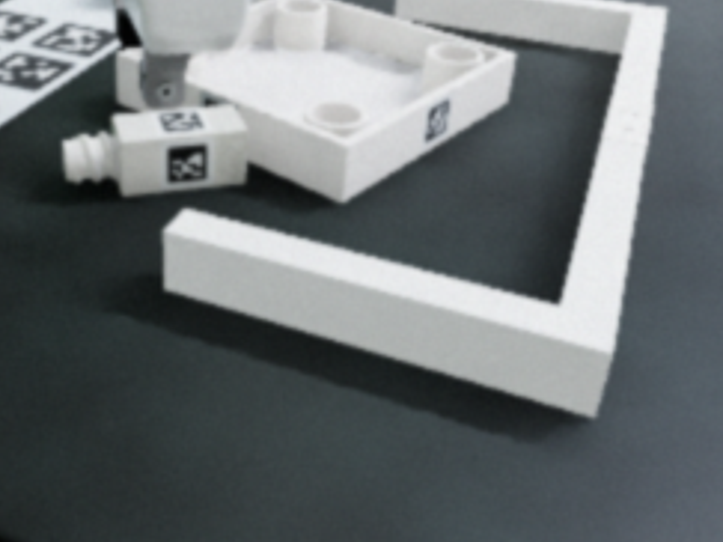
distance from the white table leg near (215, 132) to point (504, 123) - 182 mm
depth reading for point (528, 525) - 314 mm
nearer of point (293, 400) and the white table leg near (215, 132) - point (293, 400)
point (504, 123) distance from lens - 551 mm
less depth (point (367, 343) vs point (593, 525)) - point (593, 525)
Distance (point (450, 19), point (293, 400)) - 402 mm
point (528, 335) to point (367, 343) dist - 60 mm
